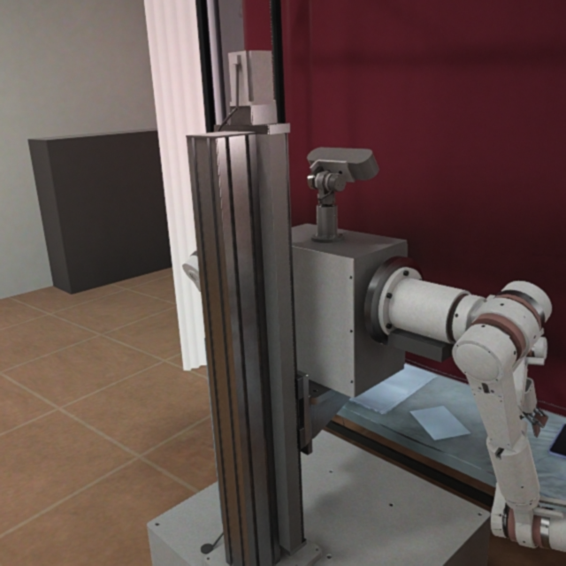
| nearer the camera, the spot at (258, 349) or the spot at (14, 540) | the spot at (258, 349) |
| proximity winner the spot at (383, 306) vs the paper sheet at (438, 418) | the spot at (383, 306) |
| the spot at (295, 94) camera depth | 2.28 meters |
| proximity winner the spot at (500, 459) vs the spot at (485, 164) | the spot at (500, 459) |
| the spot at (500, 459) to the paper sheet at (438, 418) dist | 0.68 meters |
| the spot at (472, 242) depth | 1.96 meters |
